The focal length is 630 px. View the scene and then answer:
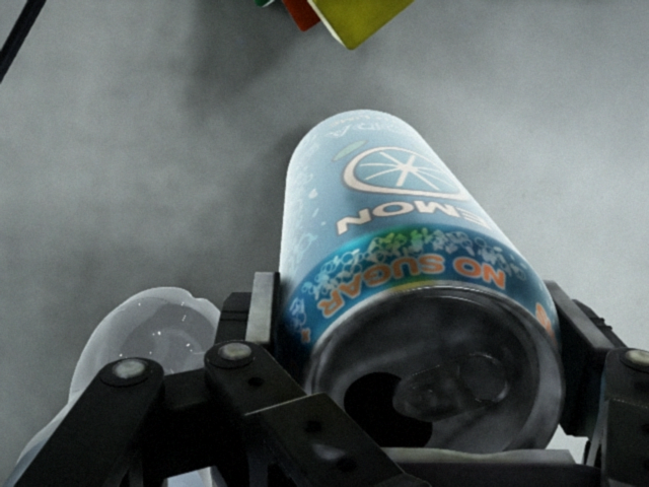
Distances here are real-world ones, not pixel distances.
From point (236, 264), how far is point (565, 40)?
0.193 meters

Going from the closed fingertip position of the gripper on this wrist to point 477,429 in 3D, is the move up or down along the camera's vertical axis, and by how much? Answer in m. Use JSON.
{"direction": "down", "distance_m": 0.024}

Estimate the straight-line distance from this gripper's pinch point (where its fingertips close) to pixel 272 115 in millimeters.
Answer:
157

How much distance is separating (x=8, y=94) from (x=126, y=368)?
23.1 centimetres

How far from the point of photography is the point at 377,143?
201 millimetres

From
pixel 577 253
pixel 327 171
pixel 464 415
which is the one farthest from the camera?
pixel 577 253

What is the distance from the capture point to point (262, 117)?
11.78 inches

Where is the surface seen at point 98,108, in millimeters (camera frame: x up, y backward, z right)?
(63, -294, -106)

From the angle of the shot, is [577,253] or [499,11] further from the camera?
[577,253]

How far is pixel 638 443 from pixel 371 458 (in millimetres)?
39

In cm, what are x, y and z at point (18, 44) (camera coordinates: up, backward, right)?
(9.5, -29.9, -14.6)

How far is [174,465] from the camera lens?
113 mm

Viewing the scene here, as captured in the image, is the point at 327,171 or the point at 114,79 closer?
the point at 327,171

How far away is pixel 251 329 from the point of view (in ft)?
0.423

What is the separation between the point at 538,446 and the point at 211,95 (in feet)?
0.725

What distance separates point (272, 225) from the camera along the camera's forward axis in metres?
0.319

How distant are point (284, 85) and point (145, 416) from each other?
0.219 metres

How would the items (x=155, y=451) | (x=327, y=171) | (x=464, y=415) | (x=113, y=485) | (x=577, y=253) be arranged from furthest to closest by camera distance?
(x=577, y=253)
(x=327, y=171)
(x=464, y=415)
(x=155, y=451)
(x=113, y=485)

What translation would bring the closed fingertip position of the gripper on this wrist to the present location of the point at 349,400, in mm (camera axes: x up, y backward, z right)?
(-29, -6, -13)

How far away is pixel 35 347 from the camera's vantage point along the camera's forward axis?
338mm

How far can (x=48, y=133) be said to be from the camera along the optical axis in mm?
297

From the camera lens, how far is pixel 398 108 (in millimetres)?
301

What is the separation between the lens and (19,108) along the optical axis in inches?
11.50

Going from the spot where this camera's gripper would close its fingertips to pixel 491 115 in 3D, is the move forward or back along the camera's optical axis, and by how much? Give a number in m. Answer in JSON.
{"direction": "forward", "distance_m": 0.135}

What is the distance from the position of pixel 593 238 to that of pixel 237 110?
7.71 inches

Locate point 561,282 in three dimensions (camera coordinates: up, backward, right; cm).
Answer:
(-2.1, -33.9, 12.8)
